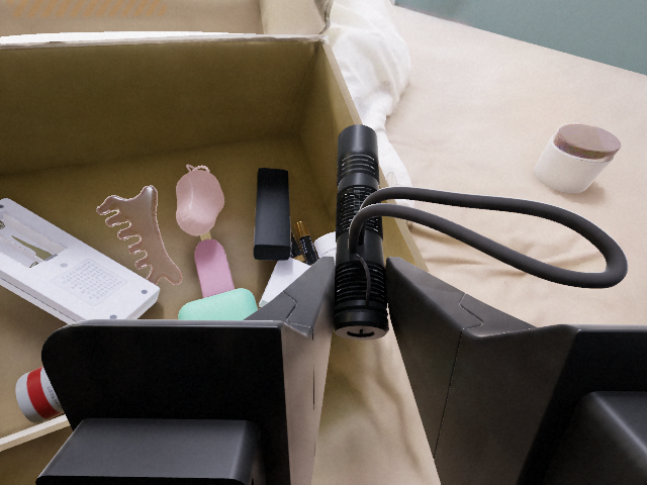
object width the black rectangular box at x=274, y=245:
2.6 cm
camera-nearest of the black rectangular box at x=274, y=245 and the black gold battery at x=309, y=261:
the black rectangular box
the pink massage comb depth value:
24.0 cm
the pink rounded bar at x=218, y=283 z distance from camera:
23.7 cm
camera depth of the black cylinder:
11.9 cm
